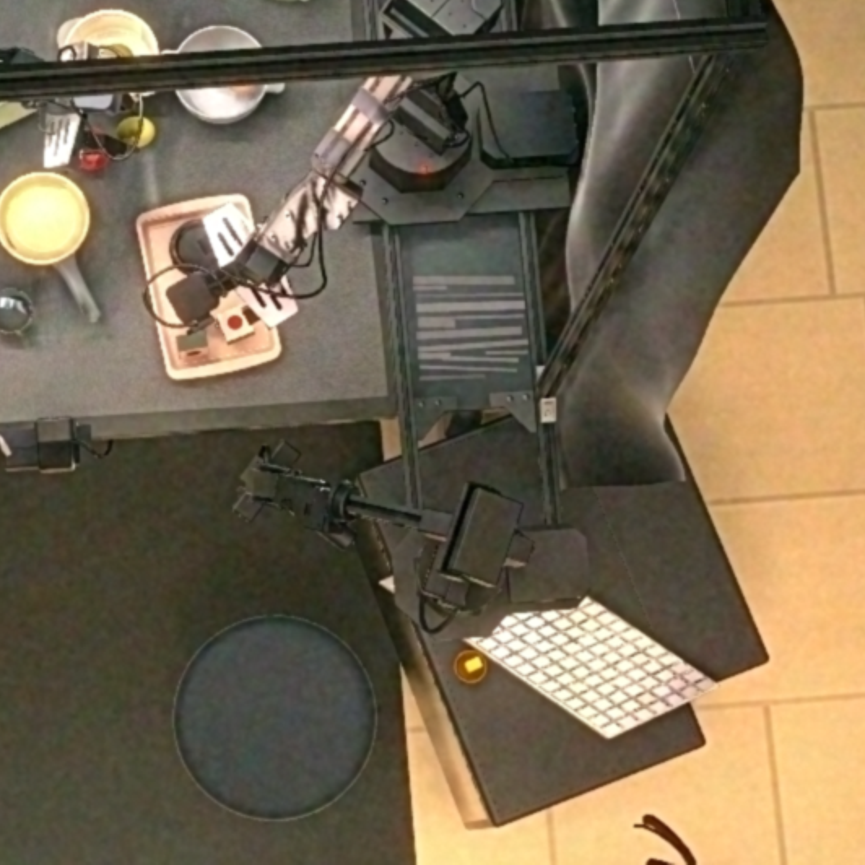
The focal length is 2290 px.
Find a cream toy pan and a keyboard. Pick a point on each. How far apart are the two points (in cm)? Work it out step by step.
Cream toy pan: pixel (38, 202), depth ≈ 283.4 cm
Keyboard: pixel (604, 696), depth ≈ 296.9 cm
Difference in the image plane ≈ 95.2 cm
Depth difference = 296.9 - 283.4 = 13.5 cm
Distance = sqrt(difference in the image plane^2 + depth difference^2) = sqrt(95.2^2 + 13.5^2) = 96.2 cm
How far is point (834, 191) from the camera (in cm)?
365.4
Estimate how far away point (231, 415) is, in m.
2.792
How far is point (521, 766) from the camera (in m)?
2.968
